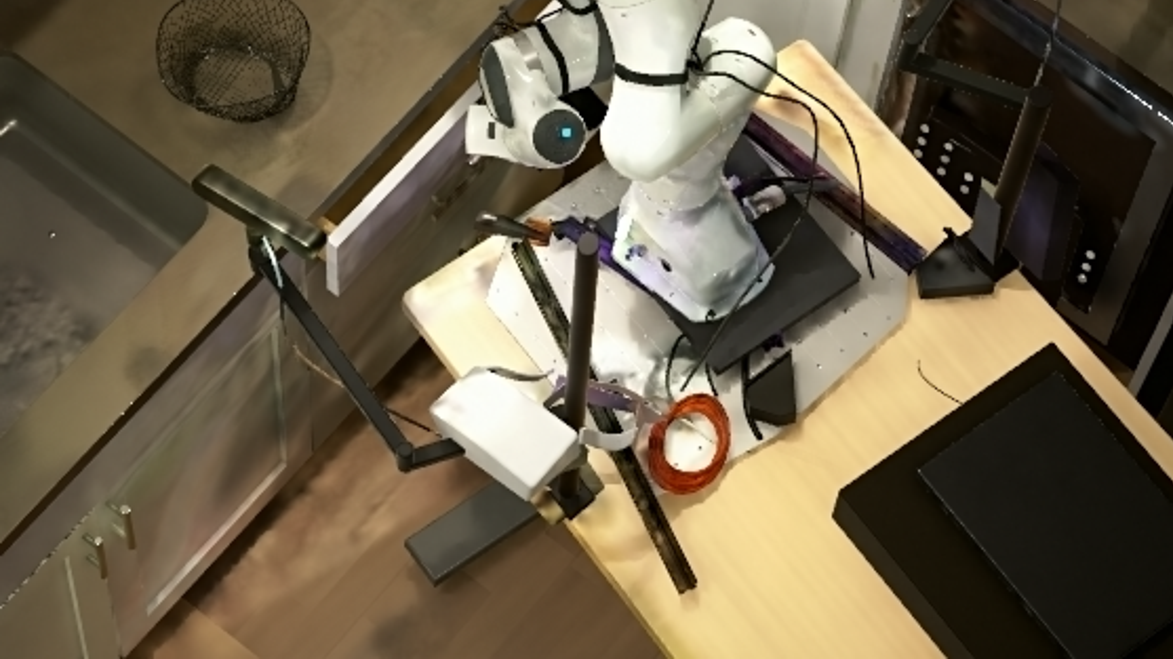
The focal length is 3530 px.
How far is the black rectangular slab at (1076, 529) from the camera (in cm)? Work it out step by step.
Physical span ≈ 34.0 cm
Edges: (987, 421), (1159, 629)
Span in pixels = √((1159 - 987)² + (629 - 421)²) = 270 px
Distance = focal length × physical span / span in pixels = 3530 × 34.0 / 270 = 444.5 cm
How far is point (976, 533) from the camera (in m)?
4.40
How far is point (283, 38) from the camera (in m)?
4.66
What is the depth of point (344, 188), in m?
4.64
